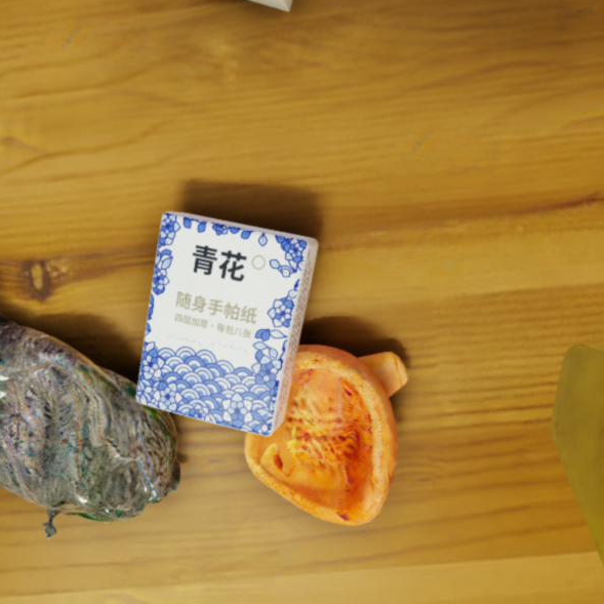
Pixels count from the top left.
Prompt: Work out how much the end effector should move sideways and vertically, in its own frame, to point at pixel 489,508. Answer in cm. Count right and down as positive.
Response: [7.3, 10.8]

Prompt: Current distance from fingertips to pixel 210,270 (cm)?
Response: 9.8

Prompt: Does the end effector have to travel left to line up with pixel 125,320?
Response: yes

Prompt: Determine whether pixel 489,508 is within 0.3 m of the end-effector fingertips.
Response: yes

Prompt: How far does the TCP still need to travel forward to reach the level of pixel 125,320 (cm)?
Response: 11.2

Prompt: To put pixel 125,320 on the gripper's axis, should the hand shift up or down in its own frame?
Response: down

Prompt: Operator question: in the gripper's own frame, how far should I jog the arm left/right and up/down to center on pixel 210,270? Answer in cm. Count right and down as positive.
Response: [-1.7, 2.3]

